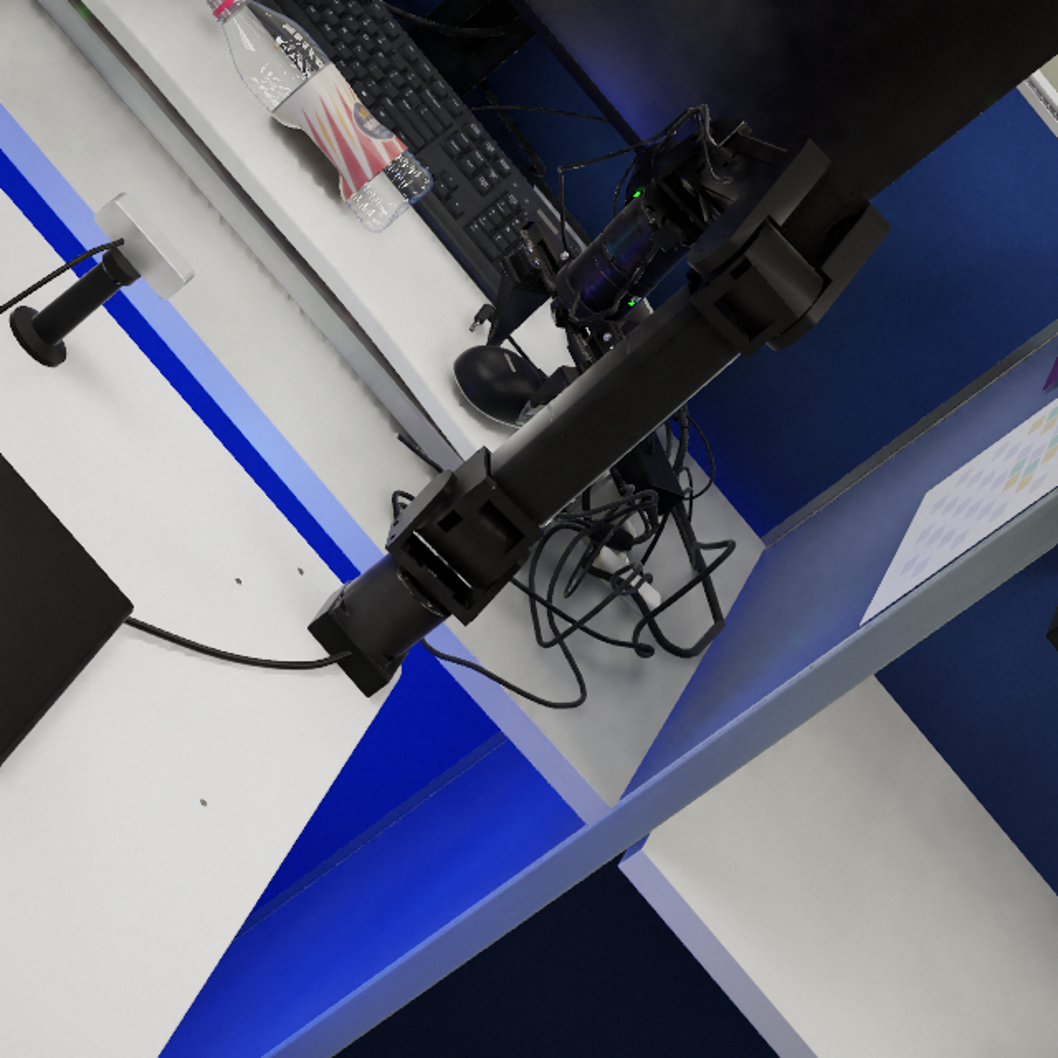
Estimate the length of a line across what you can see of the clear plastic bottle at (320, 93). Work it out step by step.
Real size: about 5.9 cm
Endpoints: (284, 125), (342, 75)
Size in pixels = sqrt((342 - 284)^2 + (125 - 75)^2) = 77 px
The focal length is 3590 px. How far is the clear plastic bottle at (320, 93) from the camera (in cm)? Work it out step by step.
Distance from the camera = focal length * real size / size in pixels = 3590 * 5.9 / 77 = 275.1 cm
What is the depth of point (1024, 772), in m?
3.201
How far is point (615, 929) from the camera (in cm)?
335.7
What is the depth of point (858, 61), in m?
2.860
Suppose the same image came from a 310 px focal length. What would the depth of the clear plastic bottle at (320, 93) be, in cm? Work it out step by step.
Distance from the camera = focal length * real size / size in pixels = 310 * 5.9 / 77 = 23.8 cm
